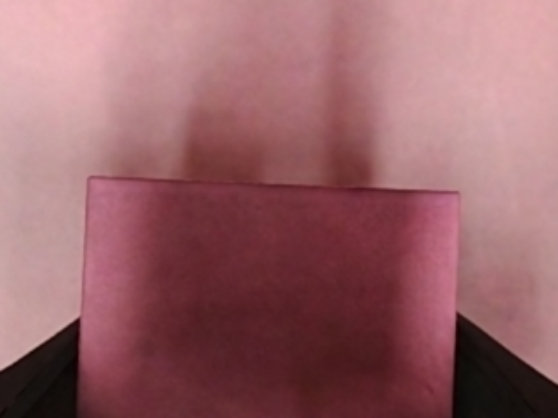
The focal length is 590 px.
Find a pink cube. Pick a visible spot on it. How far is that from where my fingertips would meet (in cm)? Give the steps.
Where the fingertips would meet: pixel (268, 342), depth ≈ 12.1 cm
Pink cube: pixel (306, 362), depth ≈ 9.3 cm
Forward = object depth - fingertip depth = 9.3 - 12.1 = -2.8 cm
Right of the fingertips ≈ 0.8 cm
Down from the fingertips ≈ -0.2 cm
Straight-line distance = sqrt(forward^2 + right^2 + down^2) = sqrt((-2.8)^2 + 0.8^2 + (-0.2)^2) = 2.9 cm
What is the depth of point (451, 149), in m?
0.189
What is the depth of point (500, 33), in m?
0.190
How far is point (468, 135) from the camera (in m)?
0.189
